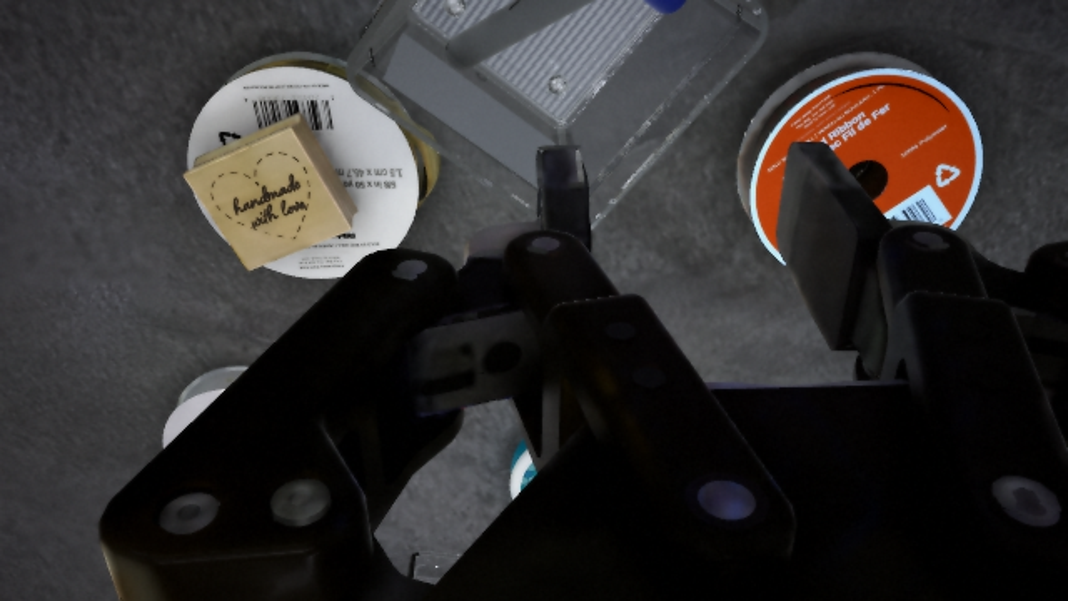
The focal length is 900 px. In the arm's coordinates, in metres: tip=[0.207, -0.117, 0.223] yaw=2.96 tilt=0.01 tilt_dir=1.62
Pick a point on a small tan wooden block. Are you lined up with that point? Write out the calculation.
Small tan wooden block: at (262, 186)
Going straight down, the gripper lands: above the image
Gap right in the image ≈ -0.135 m
Gap up in the image ≈ -0.081 m
Image right, in the arm's axes = (cos(yaw), sin(yaw)) = (cos(2.96), sin(2.96)) = (-0.984, 0.181)
Image up, in the arm's axes = (-sin(yaw), cos(yaw)) = (-0.181, -0.984)
Move = gap right * image right + gap up * image up = -0.135 * (-0.984, 0.181) + (-0.081) * (-0.181, -0.984) = (0.148, 0.055) m
Target = tip + move = (0.207, -0.117) + (0.148, 0.055) = (0.355, -0.062) m
Distance to move = sqrt(0.148^2 + 0.055^2) = 0.158 m
Lined up (within 0.02 m)? 0.158 >= 0.02, so no
